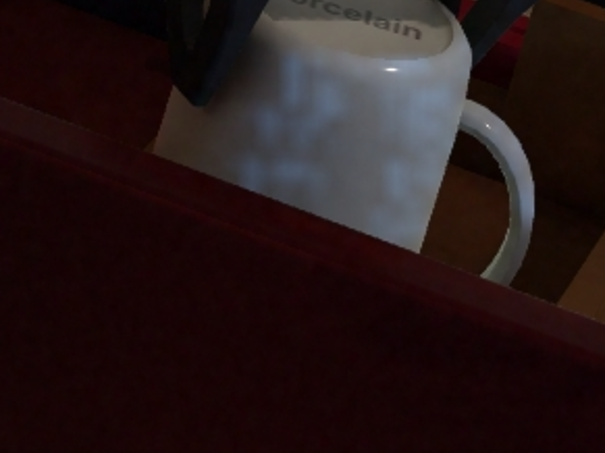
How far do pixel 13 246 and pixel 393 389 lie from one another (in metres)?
0.097

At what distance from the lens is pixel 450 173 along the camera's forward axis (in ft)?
4.453

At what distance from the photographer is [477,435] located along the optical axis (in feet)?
3.541

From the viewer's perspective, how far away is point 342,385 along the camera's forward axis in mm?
1086

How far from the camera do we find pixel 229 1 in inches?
46.08

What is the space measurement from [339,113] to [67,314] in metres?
0.121

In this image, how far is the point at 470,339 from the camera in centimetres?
107.0

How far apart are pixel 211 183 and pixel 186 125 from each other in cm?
12.2

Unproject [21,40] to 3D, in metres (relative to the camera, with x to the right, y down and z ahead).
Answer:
(-0.083, -0.055, 1.379)

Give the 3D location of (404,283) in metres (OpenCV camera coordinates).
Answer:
(0.024, 0.013, 1.073)

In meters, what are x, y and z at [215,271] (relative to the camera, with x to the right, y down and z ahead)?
(-0.020, 0.010, 1.084)

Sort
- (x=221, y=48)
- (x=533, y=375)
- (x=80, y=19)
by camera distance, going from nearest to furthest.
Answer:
(x=533, y=375) → (x=221, y=48) → (x=80, y=19)

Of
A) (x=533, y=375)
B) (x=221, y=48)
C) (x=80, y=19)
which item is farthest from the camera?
(x=80, y=19)

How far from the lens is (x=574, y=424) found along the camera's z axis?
1.070 meters

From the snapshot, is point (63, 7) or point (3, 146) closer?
point (3, 146)

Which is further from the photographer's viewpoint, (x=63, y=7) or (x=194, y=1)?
(x=63, y=7)

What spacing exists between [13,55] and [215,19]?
0.197 metres

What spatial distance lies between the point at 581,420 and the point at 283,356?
72 mm

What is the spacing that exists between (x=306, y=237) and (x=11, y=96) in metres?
0.281

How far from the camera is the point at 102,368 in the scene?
1104mm

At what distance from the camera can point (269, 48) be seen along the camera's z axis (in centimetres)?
119.0

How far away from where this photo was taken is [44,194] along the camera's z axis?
42.95 inches

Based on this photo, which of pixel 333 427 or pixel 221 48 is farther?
pixel 221 48
